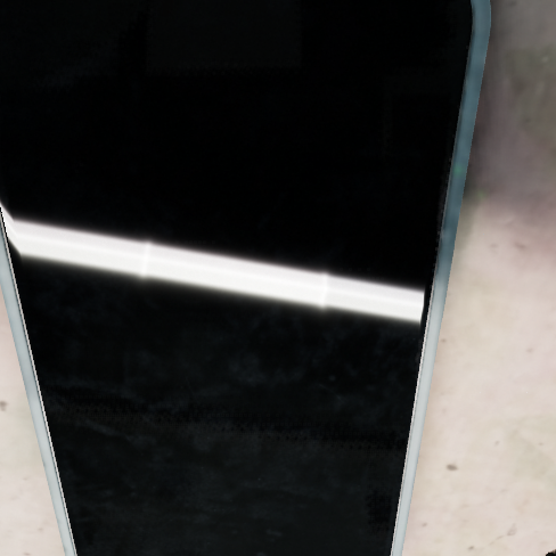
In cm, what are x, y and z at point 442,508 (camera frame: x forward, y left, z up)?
(16.6, -3.9, -5.4)

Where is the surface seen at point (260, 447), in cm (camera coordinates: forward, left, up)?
(13.6, 0.3, -3.3)

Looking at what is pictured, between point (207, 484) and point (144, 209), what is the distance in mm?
63

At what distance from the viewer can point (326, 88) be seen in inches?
3.84

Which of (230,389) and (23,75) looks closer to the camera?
(23,75)

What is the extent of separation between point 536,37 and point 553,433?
88mm

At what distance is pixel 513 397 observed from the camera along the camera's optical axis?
5.85 inches

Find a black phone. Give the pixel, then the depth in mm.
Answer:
(283,147), 102 mm

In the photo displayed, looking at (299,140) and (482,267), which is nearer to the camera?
(299,140)

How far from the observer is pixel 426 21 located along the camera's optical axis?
0.306 ft

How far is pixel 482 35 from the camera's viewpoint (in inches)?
3.73

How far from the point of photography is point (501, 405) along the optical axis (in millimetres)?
150

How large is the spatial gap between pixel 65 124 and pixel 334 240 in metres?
0.045

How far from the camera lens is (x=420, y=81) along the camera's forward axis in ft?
0.321

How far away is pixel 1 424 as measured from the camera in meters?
0.144

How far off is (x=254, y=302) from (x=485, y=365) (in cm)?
5.5

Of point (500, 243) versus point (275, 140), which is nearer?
point (275, 140)

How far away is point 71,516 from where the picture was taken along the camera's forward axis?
0.472ft
